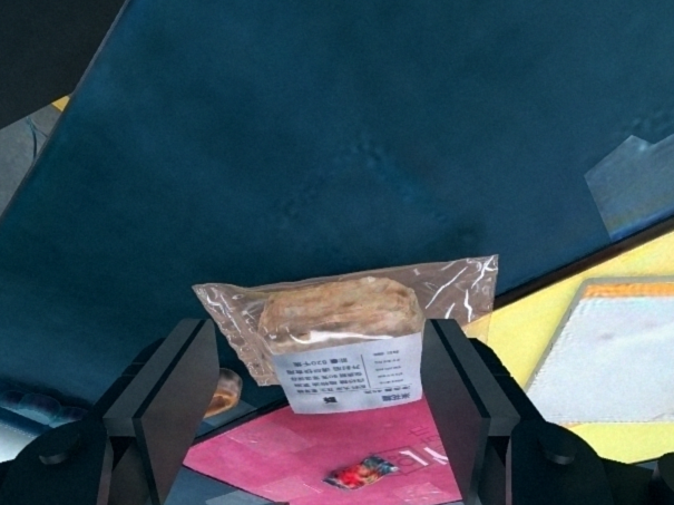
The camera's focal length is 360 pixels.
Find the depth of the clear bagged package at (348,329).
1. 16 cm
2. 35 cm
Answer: 1
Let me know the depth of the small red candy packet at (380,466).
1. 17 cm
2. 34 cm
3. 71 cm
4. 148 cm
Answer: 2
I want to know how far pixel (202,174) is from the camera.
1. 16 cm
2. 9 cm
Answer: 1
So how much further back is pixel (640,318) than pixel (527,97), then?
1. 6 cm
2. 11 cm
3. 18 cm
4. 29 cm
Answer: 1
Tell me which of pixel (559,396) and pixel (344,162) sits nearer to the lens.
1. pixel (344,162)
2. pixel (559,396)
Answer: 1
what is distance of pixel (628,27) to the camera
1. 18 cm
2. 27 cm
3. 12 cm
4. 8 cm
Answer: 3
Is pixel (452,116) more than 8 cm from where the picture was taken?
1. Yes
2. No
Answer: 1
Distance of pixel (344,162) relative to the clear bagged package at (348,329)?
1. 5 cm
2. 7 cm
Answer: 2
